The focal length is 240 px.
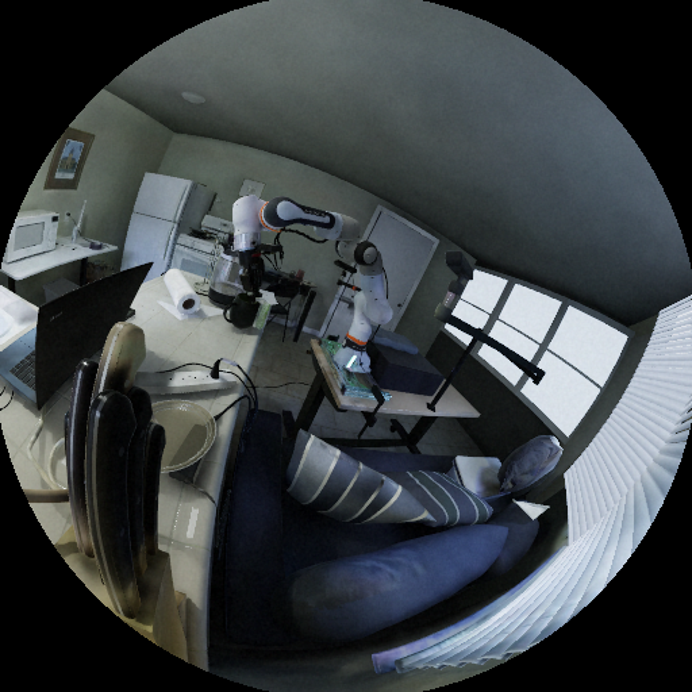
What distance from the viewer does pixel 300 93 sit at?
3.026 ft

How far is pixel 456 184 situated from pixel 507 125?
946mm

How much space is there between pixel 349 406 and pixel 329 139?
6.933ft

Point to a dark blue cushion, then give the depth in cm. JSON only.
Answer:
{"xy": [379, 579], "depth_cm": 34.0}

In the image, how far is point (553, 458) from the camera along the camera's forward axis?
680 mm

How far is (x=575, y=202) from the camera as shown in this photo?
71.5 centimetres

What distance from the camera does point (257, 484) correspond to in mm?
636

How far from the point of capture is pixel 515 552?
48.9cm

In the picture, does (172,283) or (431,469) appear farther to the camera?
(431,469)

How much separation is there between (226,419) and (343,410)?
70.7cm

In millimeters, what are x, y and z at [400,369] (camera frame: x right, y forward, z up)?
(293, 1279, -126)

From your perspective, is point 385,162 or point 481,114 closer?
point 481,114

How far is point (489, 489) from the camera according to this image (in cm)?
102.3

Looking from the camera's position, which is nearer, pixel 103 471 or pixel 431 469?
pixel 103 471

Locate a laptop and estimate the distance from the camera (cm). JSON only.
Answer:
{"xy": [143, 266], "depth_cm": 36.8}

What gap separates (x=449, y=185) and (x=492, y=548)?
2.23m

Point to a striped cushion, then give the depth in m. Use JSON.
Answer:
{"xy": [362, 495], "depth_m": 0.599}

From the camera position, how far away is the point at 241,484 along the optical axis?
1.993 feet

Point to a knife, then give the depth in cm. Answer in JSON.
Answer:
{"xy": [118, 354], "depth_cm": 7.4}

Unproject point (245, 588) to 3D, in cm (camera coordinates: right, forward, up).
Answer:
(-23.8, 33.5, -57.4)

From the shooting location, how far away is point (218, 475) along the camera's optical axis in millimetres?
317
